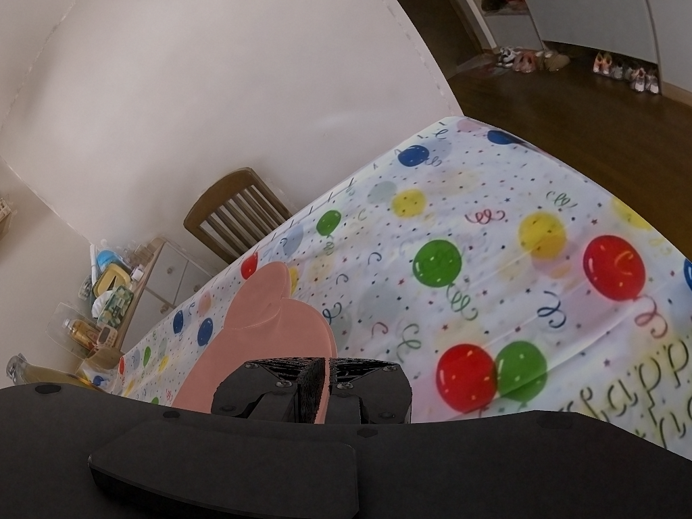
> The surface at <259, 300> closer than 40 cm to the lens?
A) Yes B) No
A) Yes
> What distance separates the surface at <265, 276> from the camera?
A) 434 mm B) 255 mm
B) 255 mm
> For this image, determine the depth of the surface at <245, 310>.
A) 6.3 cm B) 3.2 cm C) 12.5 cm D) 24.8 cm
D) 24.8 cm
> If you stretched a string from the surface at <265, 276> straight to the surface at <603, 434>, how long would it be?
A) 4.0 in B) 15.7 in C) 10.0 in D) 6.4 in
C) 10.0 in
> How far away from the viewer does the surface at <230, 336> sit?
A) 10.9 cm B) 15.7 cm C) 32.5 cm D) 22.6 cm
D) 22.6 cm
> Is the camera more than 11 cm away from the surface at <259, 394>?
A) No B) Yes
A) No
